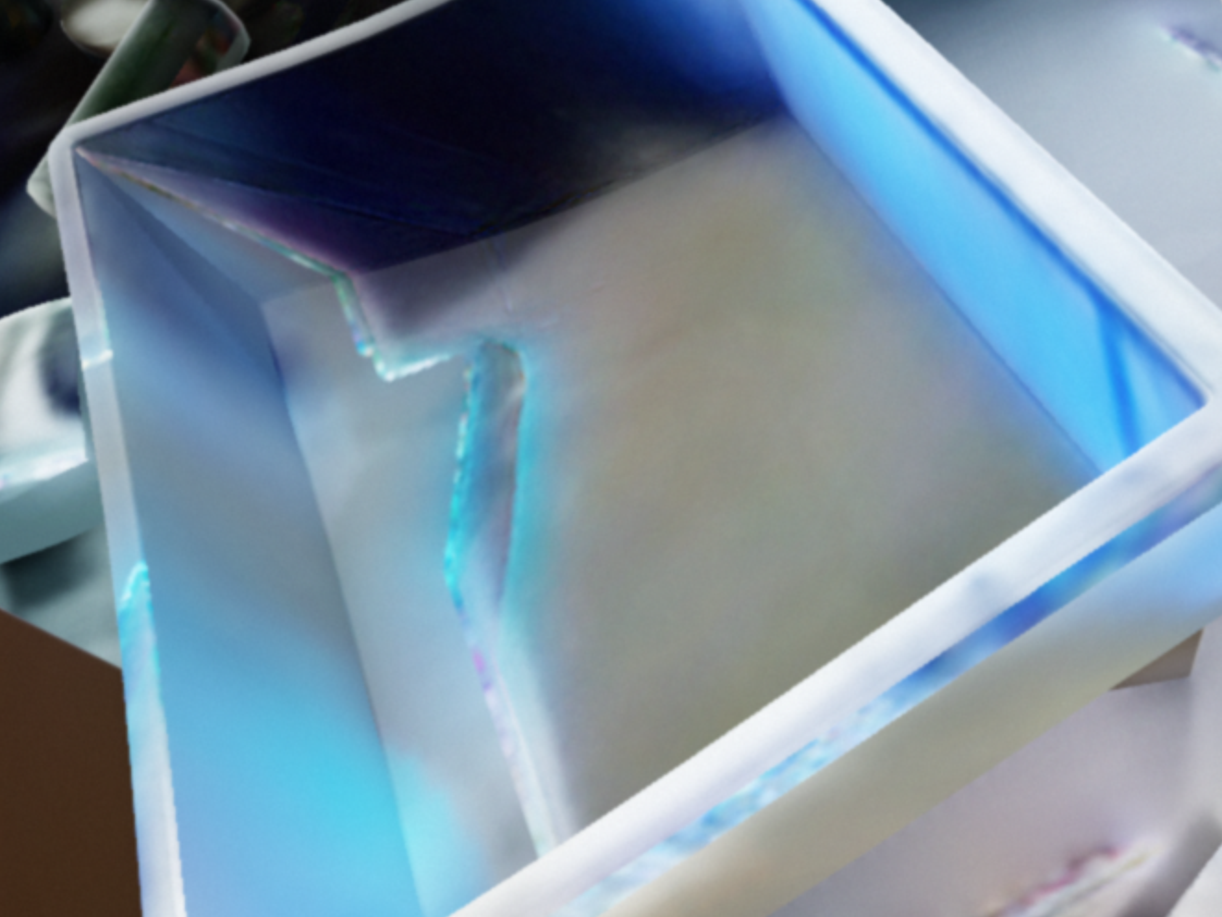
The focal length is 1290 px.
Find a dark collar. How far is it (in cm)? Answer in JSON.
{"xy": [19, 19], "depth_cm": 50.6}
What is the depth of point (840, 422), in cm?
30.8
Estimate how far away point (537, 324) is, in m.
0.37
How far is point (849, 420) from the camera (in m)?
0.31
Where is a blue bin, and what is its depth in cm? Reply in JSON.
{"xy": [821, 513], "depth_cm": 29.8}
